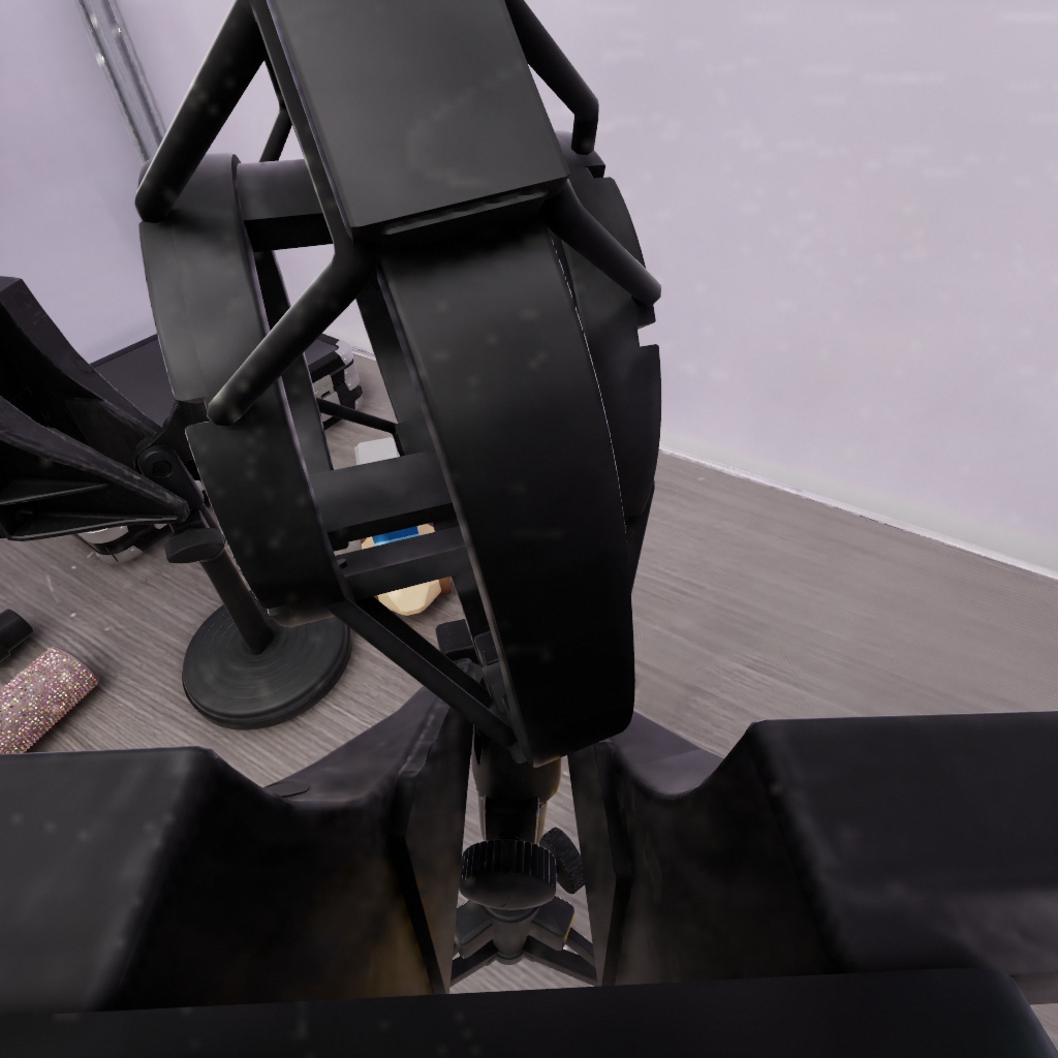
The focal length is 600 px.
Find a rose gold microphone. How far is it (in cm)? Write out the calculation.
Pixel: (41, 680)
Edge pixels: (13, 676), (56, 722)
Size in pixels = √((56 - 13)² + (722 - 676)²) = 63 px
Real size ≈ 3.9 cm
Depth = focal length × real size / size in pixels = 600 × 3.9 / 63 = 37.1 cm
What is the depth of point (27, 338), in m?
0.284
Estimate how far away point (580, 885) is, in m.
0.216
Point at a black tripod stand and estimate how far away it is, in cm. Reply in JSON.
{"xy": [489, 305], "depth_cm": 3.2}
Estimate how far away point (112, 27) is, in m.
0.648
